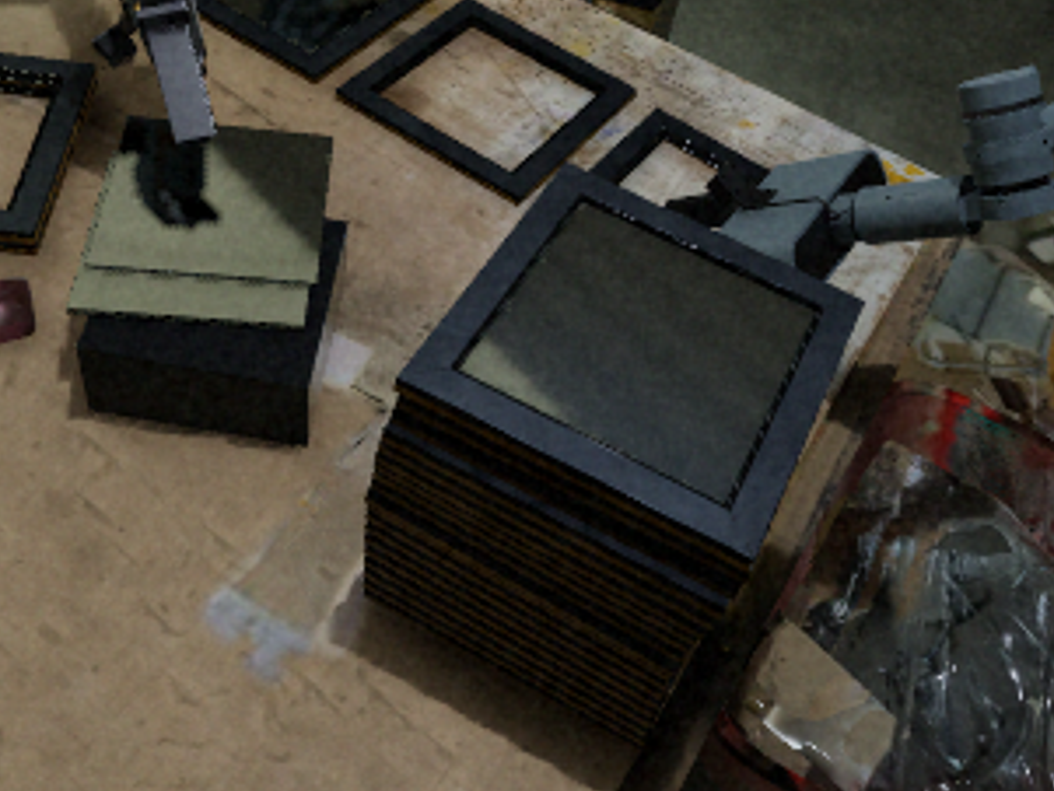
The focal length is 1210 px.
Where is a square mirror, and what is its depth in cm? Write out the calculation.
Pixel: (257, 187)
Endpoints: (105, 191), (324, 213)
Apparent size = sqrt((324 - 105)^2 + (213 - 191)^2) = 220 px
Physical size ≈ 16.1 cm
Distance from the camera = focal length * physical size / apparent size = 1210 * 16.1 / 220 = 88.5 cm
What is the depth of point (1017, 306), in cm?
246.8
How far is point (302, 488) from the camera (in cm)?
86.2
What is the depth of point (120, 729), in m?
0.733
